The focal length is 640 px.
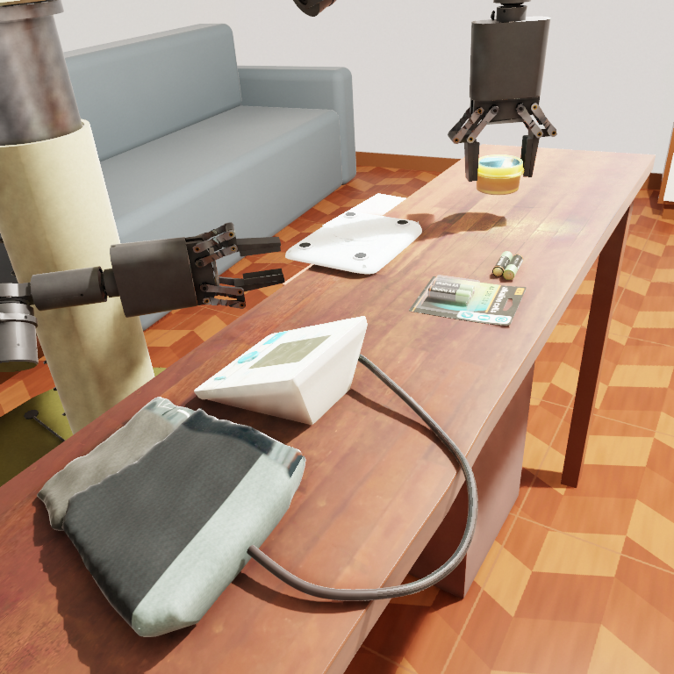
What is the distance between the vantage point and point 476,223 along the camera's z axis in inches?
36.74

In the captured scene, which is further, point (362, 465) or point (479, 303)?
point (479, 303)

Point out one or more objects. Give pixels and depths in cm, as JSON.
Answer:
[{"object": "white blood pressure monitor", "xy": [323, 368], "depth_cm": 54.0}, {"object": "air tube", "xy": [462, 462], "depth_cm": 50.2}, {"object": "round tub", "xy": [505, 182], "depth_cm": 89.1}]

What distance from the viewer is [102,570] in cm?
40.9

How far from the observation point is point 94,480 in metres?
0.497

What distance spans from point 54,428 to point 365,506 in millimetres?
1000

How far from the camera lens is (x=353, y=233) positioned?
0.888 m

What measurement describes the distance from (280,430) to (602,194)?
714 mm

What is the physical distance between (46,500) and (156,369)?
0.978 meters

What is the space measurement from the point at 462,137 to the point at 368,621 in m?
0.663

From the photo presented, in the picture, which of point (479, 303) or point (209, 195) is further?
point (209, 195)

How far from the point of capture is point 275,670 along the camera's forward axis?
0.374 meters

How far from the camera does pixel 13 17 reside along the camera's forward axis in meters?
0.740

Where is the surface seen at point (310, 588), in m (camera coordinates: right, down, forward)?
(-0.017, 0.161, 0.407)

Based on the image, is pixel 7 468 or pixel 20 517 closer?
pixel 20 517

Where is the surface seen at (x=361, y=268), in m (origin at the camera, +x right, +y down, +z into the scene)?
(0.030, -0.087, 0.801)

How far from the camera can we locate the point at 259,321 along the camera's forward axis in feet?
2.381

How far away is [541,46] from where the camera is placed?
80.9 centimetres
